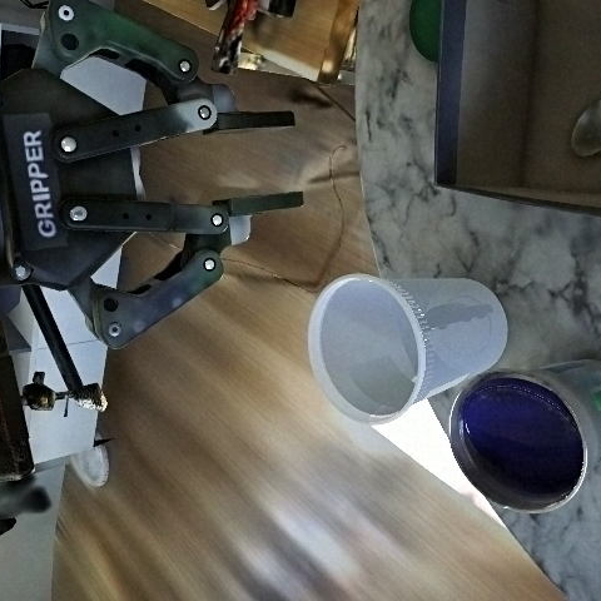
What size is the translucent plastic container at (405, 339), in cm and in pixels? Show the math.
True size ~ 16.1 cm
Edges: (308, 346), (500, 355)
Size in pixels = sqrt((500 - 308)**2 + (355 - 346)**2) = 192 px
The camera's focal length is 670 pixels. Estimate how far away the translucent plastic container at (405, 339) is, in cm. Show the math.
Depth = focal length * true size / size in pixels = 670 * 16.1 / 192 = 56.2 cm
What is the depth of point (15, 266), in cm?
24.9
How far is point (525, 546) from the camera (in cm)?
57.4
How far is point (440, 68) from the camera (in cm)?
45.2
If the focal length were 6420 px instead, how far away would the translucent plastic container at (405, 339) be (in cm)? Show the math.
Depth = focal length * true size / size in pixels = 6420 * 16.1 / 192 = 538.3 cm
